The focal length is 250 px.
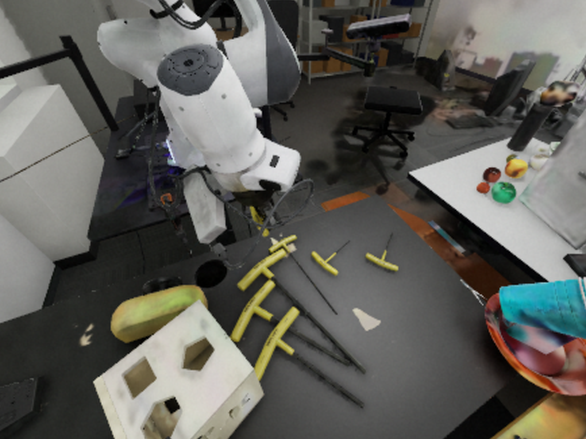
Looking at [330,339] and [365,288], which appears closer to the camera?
[330,339]

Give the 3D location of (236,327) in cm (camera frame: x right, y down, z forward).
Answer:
(-9.7, 19.4, 52.6)

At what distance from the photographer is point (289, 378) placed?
1.585ft

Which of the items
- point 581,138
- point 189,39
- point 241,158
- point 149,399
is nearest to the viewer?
point 241,158

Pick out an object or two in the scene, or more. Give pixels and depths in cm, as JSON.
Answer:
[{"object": "yellow hex key", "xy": [263, 314], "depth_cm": 54.3}]

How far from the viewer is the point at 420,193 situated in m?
1.85

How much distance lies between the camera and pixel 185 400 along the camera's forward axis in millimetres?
351

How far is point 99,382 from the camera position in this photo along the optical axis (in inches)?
14.57

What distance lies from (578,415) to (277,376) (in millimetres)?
476

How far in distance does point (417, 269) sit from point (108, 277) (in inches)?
61.54

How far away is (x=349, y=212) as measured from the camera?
2.418 ft

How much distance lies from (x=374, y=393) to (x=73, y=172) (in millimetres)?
1865

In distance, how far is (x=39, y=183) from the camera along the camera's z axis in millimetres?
1242

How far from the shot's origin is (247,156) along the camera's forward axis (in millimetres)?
326

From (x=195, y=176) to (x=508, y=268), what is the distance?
69.83 inches

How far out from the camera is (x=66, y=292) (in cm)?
145.7

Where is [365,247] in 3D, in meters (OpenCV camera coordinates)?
(0.197, 0.062, 0.653)

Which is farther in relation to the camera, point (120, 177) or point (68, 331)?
point (120, 177)
